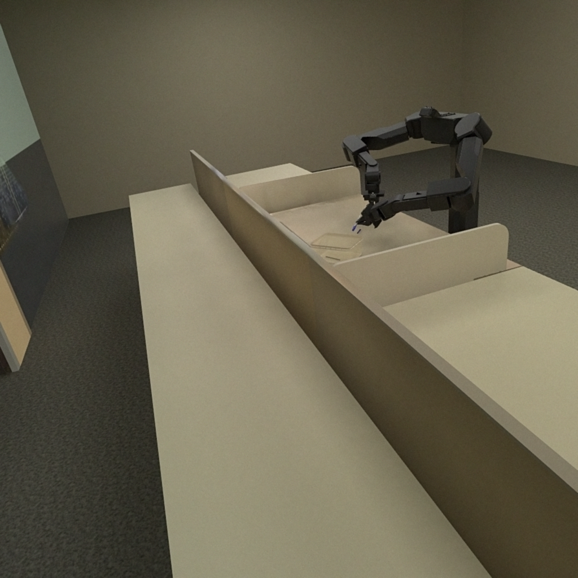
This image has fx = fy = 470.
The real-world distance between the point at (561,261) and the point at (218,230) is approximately 2.50 m.
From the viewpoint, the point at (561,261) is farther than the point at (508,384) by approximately 2.21 m.
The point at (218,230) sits 2.74 m from the camera.
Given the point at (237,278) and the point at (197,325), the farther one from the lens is the point at (237,278).
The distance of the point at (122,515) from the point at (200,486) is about 1.10 m.
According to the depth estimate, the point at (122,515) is 1.92 m from the camera.
